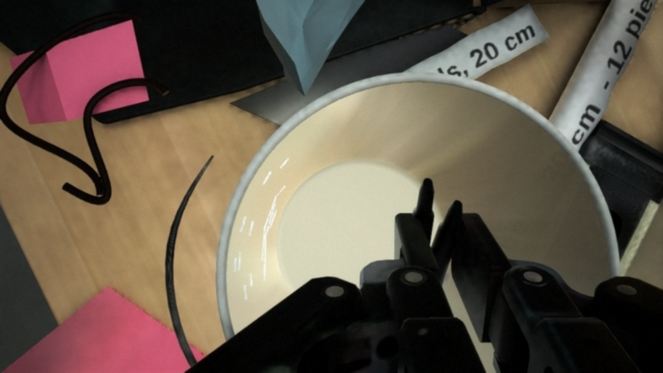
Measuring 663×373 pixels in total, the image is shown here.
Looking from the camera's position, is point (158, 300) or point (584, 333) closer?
point (584, 333)

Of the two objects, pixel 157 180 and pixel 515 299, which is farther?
pixel 157 180

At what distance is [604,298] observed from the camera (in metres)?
0.12

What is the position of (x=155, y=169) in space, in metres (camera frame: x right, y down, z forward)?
(-0.079, -0.007, 0.244)

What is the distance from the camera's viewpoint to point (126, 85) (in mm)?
157

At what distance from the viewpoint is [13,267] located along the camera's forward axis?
3.913 feet

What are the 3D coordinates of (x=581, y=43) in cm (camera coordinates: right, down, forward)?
(12.0, -6.9, 26.2)

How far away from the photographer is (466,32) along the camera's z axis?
0.26 metres

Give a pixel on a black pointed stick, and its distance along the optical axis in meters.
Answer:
(450,223), 0.161 meters

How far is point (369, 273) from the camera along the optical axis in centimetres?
13.6

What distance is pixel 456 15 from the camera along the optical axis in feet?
0.83

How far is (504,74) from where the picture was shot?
258 millimetres

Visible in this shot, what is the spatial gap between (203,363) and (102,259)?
0.17m

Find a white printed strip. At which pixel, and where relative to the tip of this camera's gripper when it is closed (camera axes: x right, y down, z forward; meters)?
[623, 33], offset (0.100, -0.086, 0.078)

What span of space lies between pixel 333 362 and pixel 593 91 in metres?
0.19

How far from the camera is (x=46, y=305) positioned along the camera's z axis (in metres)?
1.19

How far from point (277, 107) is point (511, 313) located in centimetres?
15.3

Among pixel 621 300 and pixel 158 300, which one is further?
pixel 158 300

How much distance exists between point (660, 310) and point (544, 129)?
0.159ft
